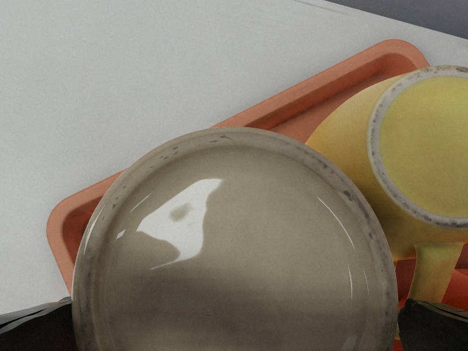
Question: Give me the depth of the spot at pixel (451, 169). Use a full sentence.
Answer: Measured from the camera, the spot at pixel (451, 169) is 13.5 centimetres away.

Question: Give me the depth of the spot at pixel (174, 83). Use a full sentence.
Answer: Measured from the camera, the spot at pixel (174, 83) is 26.7 centimetres away.

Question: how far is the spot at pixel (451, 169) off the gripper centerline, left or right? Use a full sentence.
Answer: Lining my fingers up with the spot at pixel (451, 169) takes a sideways move of 6.8 centimetres to the right.

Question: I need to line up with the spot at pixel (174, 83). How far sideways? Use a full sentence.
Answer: In the left-right direction, the spot at pixel (174, 83) is displaced from the claw by 4.5 centimetres to the left.

